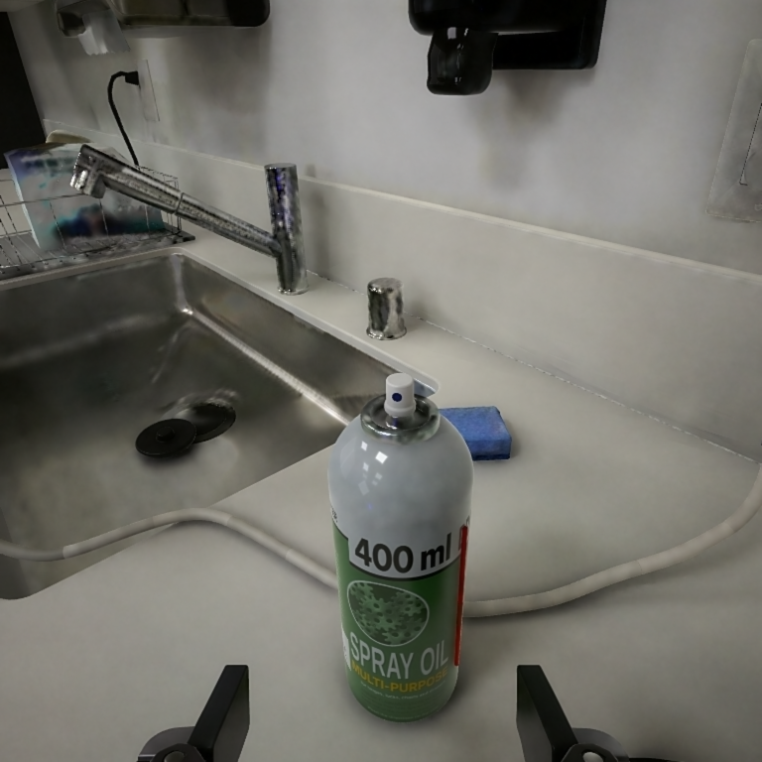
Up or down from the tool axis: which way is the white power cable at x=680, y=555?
down

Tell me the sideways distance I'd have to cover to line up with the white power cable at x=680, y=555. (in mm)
right: 183 mm

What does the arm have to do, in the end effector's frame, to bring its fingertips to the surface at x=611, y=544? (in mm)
right: 163 mm; down: 27 mm; forward: 198 mm

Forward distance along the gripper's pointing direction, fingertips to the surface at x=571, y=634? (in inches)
about 5.4 in

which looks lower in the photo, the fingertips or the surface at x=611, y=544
the fingertips

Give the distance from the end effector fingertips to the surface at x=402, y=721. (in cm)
about 12.3 cm

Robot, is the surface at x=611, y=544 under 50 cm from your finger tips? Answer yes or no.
yes

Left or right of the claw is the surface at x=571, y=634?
right

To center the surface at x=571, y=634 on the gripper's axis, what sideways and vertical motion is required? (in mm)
right: 113 mm; down: 60 mm

